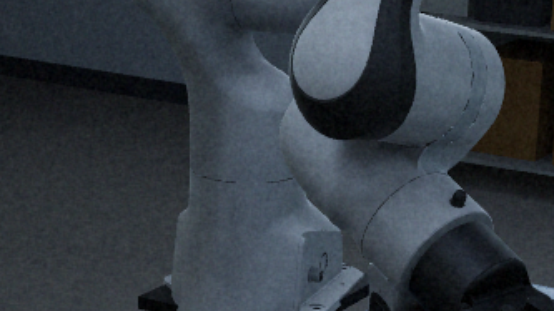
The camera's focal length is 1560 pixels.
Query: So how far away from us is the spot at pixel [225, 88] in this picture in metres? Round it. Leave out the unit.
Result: 1.5
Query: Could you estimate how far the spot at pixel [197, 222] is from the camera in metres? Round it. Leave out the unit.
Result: 1.5
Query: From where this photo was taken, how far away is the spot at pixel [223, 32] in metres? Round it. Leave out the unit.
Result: 1.5
